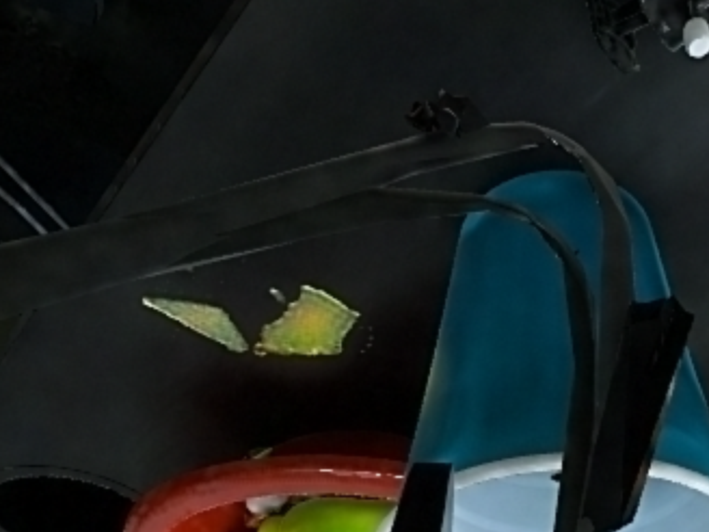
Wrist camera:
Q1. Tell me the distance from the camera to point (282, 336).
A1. The depth of point (282, 336) is 340 millimeters.

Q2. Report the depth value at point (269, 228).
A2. The image puts point (269, 228) at a depth of 72 millimeters.

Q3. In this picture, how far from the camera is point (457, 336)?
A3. From the lens, point (457, 336) is about 236 millimeters away.

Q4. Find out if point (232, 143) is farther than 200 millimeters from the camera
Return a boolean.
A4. true

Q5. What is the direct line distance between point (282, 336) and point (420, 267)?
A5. As the crow flies, point (282, 336) to point (420, 267) is 62 millimeters.

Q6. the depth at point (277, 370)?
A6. Looking through the camera, point (277, 370) is about 354 millimeters away.

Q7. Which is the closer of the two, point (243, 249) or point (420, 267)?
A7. Between point (420, 267) and point (243, 249), the nearer to the camera turns out to be point (243, 249).

